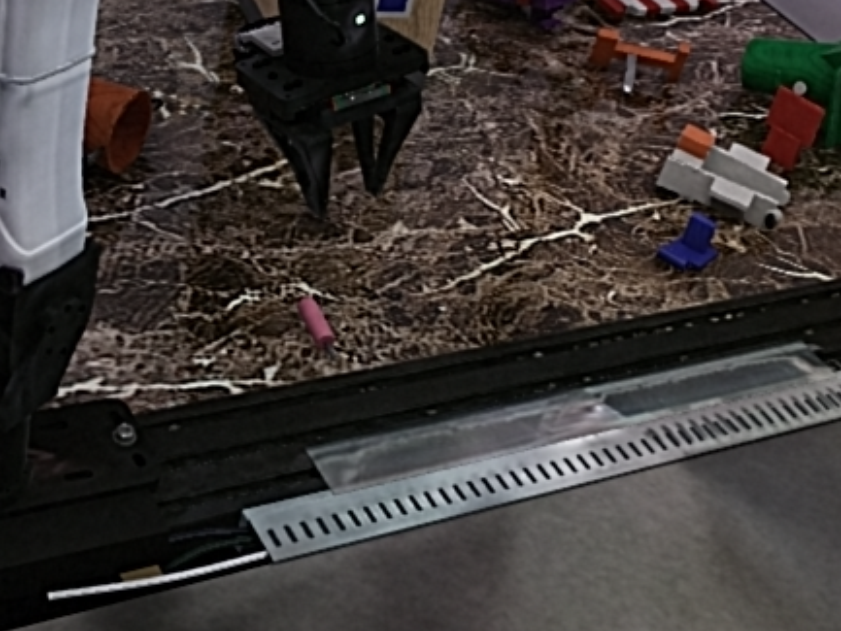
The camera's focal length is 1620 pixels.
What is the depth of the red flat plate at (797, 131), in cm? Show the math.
Real size ≈ 6.2 cm
Edges: (775, 163), (803, 97)
Size in pixels = √((803 − 775)² + (163 − 97)²) = 72 px
Depth = focal length × real size / size in pixels = 1620 × 6.2 / 72 = 139.5 cm
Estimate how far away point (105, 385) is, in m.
0.957
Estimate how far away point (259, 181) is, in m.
1.166
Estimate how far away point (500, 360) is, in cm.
106.8
